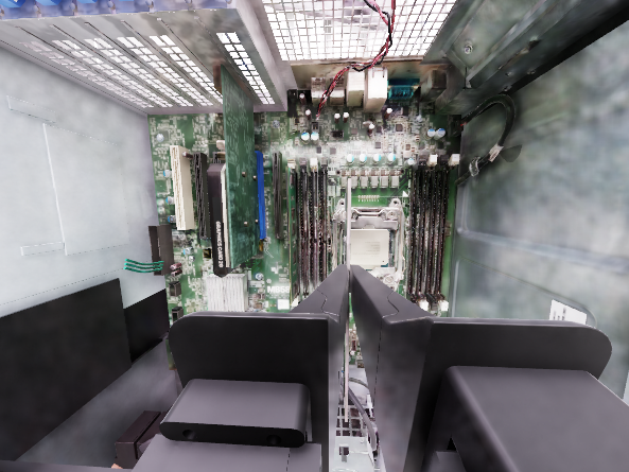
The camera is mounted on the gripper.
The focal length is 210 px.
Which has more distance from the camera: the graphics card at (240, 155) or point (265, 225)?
Point (265, 225) is more distant.
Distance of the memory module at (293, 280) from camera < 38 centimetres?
yes
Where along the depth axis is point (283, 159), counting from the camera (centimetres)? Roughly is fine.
About 22 centimetres.
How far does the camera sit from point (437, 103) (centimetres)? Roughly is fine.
The depth is 19 centimetres.
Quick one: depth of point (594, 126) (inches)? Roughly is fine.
Roughly 4 inches from the viewpoint.
